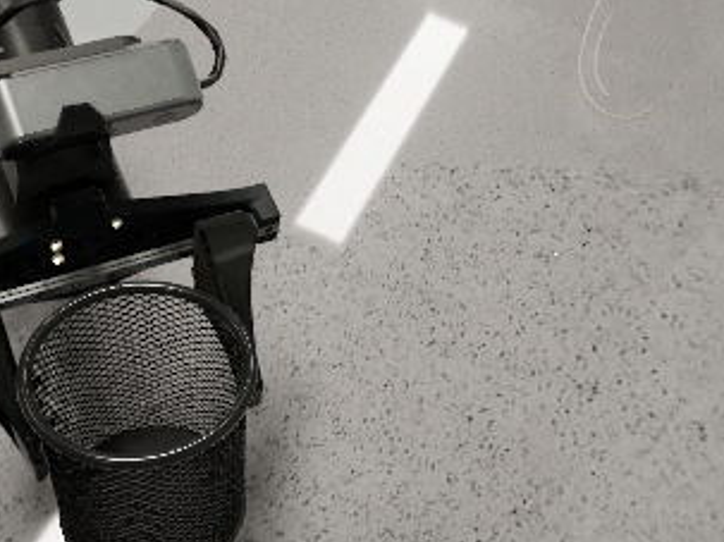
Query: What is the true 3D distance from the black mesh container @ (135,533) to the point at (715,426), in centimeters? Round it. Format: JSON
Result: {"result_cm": 36}
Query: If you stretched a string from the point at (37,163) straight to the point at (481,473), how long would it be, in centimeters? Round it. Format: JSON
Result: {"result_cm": 29}
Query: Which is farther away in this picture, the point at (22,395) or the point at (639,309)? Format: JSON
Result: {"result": "point at (639,309)"}
